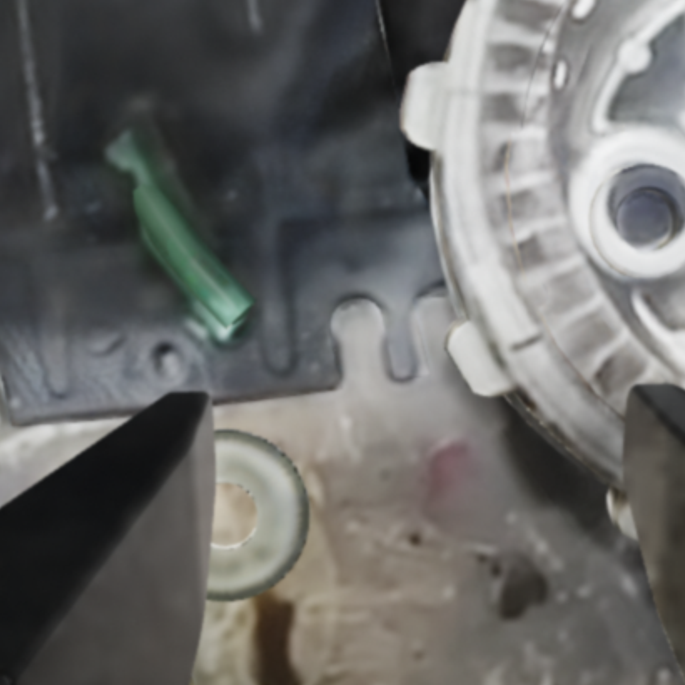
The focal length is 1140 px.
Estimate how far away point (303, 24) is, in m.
0.191
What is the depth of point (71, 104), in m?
0.190
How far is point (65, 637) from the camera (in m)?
0.065
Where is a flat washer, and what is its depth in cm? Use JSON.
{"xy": [264, 567], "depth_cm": 19.5}
